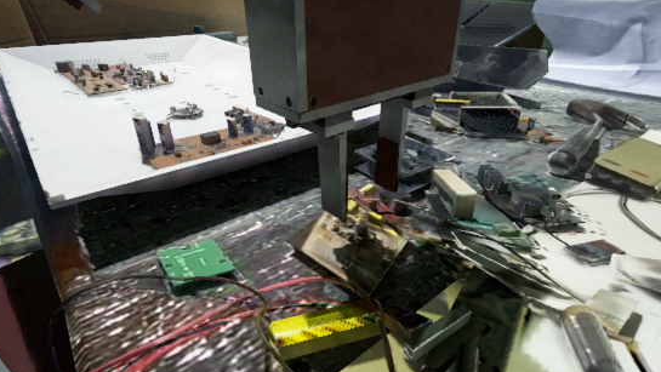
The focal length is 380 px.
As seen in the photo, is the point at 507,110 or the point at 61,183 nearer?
the point at 61,183

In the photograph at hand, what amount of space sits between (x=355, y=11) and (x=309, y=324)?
0.570ft

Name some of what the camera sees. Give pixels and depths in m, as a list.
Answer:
- white sheet [642, 27]: 0.808 m
- small dark flat plate [604, 252]: 0.294 m

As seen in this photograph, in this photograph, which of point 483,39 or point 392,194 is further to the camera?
point 483,39

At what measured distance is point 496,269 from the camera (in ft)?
0.905

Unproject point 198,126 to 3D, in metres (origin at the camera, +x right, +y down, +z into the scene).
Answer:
(-0.184, -0.083, 0.548)

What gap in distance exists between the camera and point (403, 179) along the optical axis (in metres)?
0.395

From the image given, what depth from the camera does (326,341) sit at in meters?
0.215

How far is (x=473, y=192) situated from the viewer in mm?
320

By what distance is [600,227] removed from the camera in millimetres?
334

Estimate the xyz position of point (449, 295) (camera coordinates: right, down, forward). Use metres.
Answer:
(0.084, 0.077, 0.263)

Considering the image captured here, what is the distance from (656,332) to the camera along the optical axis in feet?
0.760

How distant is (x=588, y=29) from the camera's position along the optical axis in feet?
2.836

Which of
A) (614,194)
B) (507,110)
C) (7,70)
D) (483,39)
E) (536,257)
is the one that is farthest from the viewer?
(483,39)

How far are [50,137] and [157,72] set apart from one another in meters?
0.479

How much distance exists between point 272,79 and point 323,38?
3.6 cm

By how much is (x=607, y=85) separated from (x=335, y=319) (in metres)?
0.867

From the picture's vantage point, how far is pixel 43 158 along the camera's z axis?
0.347m
